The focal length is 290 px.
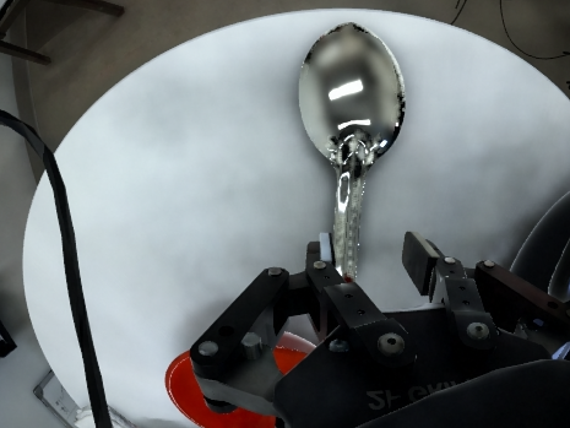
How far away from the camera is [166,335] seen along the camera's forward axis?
26.2 centimetres

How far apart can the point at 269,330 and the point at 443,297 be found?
65mm

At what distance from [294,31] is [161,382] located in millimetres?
378

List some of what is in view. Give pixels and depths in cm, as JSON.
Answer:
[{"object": "large steel serving spoon", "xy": [364, 75], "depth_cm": 15.5}, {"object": "furniture", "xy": [83, 1], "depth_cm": 59.2}]

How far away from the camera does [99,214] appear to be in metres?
0.223

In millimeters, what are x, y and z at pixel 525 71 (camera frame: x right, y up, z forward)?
(192, 111, 159)

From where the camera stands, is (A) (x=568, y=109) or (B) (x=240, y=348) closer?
(B) (x=240, y=348)

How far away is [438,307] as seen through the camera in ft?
0.297

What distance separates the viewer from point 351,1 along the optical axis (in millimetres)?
739

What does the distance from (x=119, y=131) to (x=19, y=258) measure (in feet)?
3.543

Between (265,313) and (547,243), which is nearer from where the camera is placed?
(265,313)

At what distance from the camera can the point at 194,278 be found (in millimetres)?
235

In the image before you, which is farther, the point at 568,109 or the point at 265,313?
the point at 568,109

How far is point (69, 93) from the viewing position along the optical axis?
89.3cm

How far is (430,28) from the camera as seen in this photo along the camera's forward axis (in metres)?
0.158

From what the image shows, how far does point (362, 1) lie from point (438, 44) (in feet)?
2.642

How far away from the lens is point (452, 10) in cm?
70.6

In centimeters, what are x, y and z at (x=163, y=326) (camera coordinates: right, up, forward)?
(-11.9, -11.1, 25.8)
